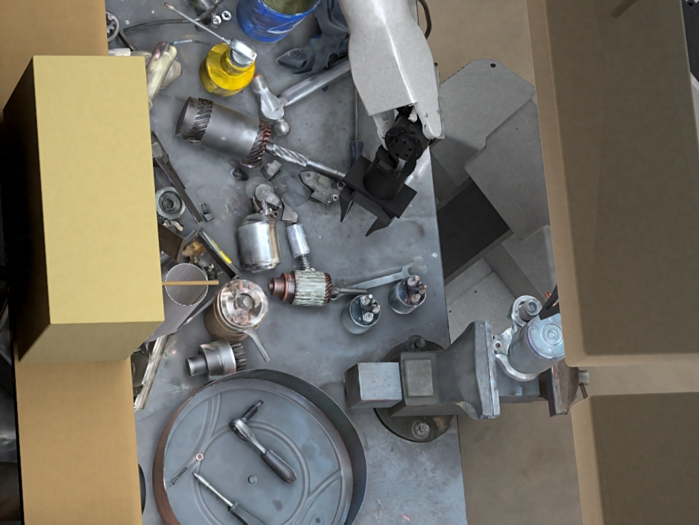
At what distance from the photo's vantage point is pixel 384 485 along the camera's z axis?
421.1cm

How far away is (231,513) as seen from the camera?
4121 mm

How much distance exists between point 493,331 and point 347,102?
88.7cm

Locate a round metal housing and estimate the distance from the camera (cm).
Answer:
(226, 316), 408.4 cm

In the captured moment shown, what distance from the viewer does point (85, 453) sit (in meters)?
3.484

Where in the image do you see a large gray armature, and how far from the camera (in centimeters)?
(233,138), 421.2 centimeters

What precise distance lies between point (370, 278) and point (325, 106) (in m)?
0.287

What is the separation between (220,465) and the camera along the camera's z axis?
4138 mm

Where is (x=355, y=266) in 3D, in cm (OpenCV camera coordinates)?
(1.0, 0.7, 428.8)

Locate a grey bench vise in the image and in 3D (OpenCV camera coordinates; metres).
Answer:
(469, 371), at (0.181, 0.164, 4.128)

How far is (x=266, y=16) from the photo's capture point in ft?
13.849

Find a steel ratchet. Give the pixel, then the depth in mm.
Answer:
(249, 438), 4142 mm

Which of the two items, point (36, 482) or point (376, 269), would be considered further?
point (376, 269)

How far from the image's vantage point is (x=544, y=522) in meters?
5.311

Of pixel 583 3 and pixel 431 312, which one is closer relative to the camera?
pixel 583 3

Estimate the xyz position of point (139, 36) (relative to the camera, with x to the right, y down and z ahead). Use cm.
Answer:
(-32.9, -35.3, 428.0)

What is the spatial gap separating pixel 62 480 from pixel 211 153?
3.041 feet

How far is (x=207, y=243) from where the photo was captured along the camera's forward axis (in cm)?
418.6

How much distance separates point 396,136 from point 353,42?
15.0 centimetres

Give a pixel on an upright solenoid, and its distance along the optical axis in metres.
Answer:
(353,321), 4.211 metres

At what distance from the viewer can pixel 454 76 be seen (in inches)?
200.72

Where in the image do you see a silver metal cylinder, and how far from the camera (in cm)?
(256, 240), 418.8 cm

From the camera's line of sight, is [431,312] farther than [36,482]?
Yes
